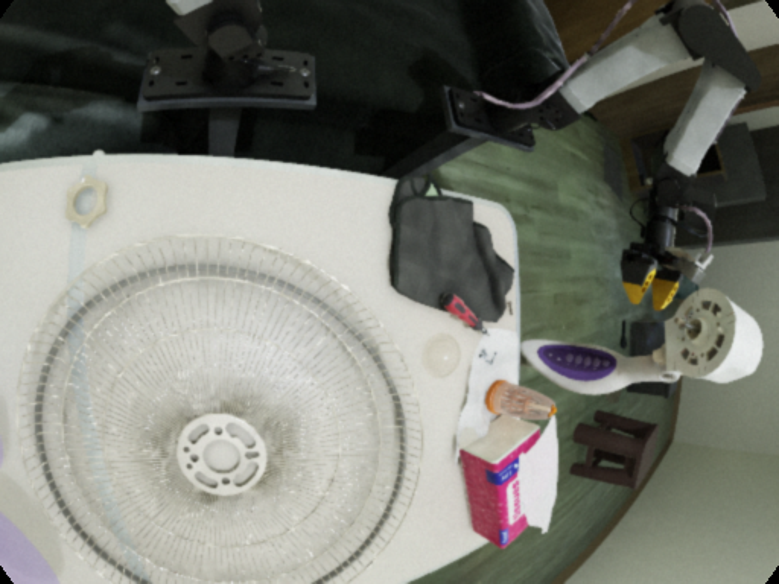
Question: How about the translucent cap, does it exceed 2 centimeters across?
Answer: yes

